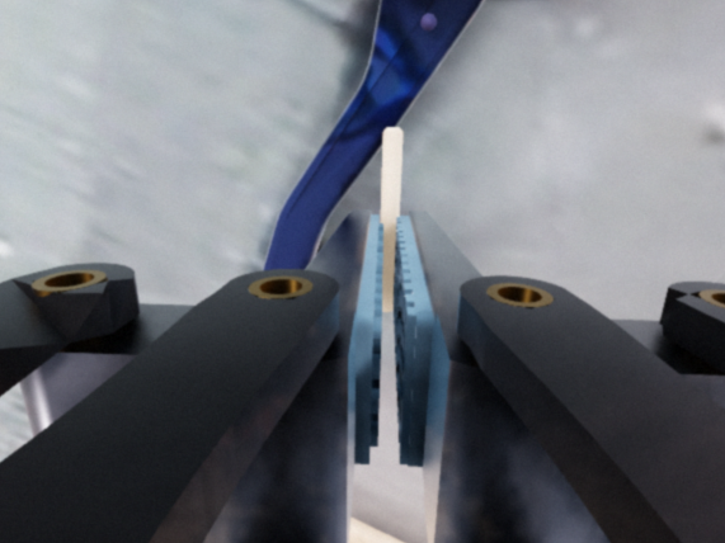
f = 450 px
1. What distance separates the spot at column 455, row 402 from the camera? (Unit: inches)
1.6 in
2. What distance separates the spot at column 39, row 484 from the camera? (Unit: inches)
0.8 in
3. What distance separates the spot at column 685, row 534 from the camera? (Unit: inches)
0.7 in
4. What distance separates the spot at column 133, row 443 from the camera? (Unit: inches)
0.9 in
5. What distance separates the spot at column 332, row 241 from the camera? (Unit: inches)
3.2 in
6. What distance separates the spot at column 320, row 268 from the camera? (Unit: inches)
2.6 in
